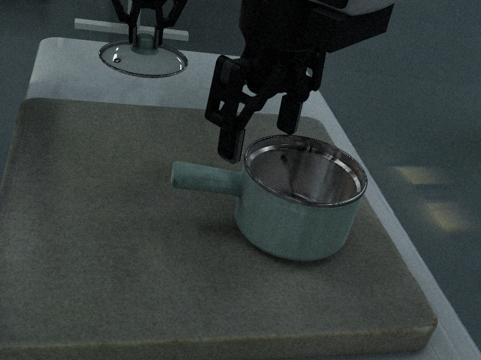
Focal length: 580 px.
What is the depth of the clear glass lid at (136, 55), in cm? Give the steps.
Physical span ≈ 15.6 cm
Edges: (98, 55), (184, 55)
Apparent span = 184 − 98 = 86 px
Depth = focal length × physical span / apparent span = 580 × 15.6 / 86 = 105.2 cm
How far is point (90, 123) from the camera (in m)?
0.909
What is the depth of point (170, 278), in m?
0.666
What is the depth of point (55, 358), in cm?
57.3
